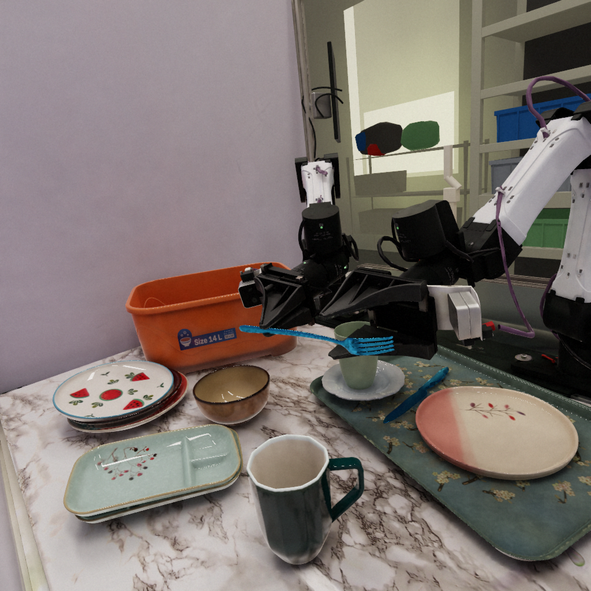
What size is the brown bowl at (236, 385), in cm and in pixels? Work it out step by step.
Actual size ~ 12.2 cm
Edges: (198, 407), (270, 383)
Size in pixels = sqrt((270 - 198)**2 + (407 - 383)**2) = 76 px
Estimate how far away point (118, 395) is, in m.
0.749
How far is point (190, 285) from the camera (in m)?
1.080
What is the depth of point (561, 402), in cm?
62.3
